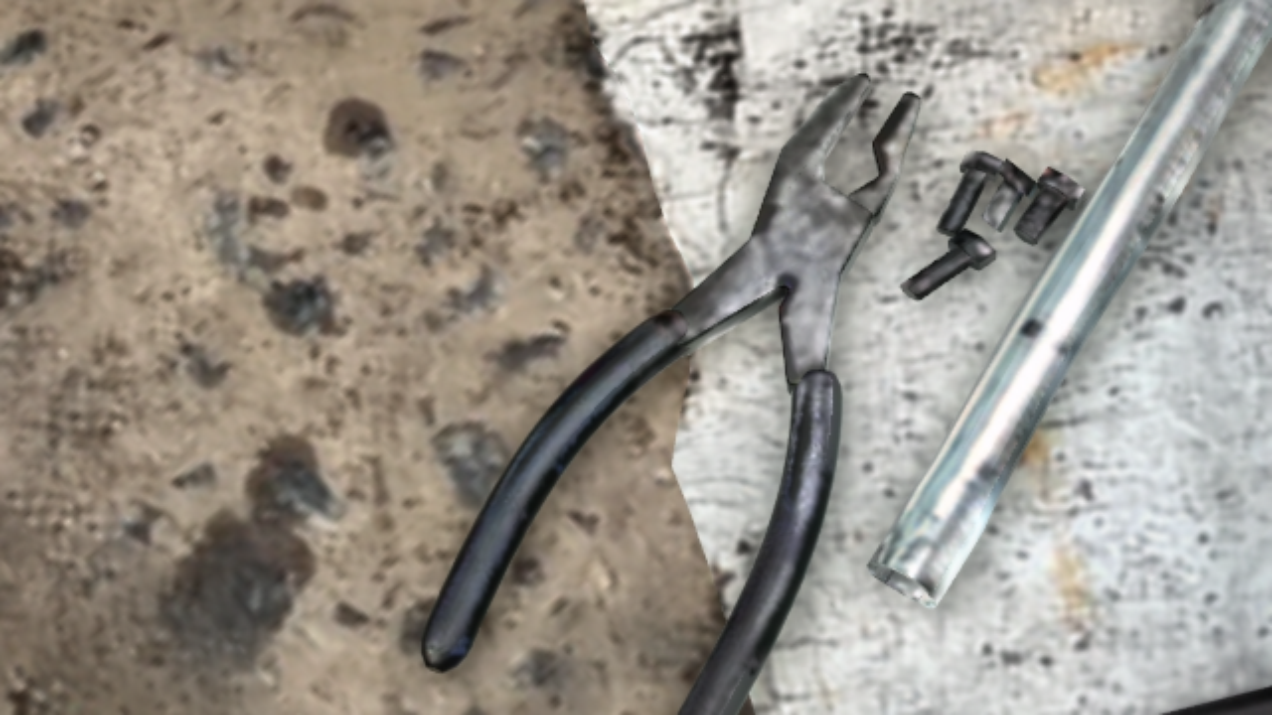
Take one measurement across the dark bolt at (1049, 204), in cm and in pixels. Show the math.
True size ~ 1.7 cm
Endpoints: (1025, 241), (1068, 177)
Size in pixels = sqrt((1068 - 1025)**2 + (241 - 177)**2) = 77 px
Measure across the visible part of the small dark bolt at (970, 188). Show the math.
True size ~ 2.0 cm
Endpoints: (946, 236), (988, 153)
Size in pixels = sqrt((988 - 946)**2 + (236 - 153)**2) = 93 px
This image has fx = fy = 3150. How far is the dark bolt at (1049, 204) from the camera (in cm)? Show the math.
Distance = focal length * true size / size in pixels = 3150 * 1.7 / 77 = 69.5 cm
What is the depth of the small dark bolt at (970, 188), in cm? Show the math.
Distance = focal length * true size / size in pixels = 3150 * 2.0 / 93 = 67.7 cm
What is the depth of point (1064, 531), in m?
0.67
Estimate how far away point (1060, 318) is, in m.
0.67
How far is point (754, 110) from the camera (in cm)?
71.1
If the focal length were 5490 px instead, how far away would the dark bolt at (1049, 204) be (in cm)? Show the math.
Distance = focal length * true size / size in pixels = 5490 * 1.7 / 77 = 121.2 cm
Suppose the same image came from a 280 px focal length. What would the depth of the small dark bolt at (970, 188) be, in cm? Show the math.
Distance = focal length * true size / size in pixels = 280 * 2.0 / 93 = 6.0 cm
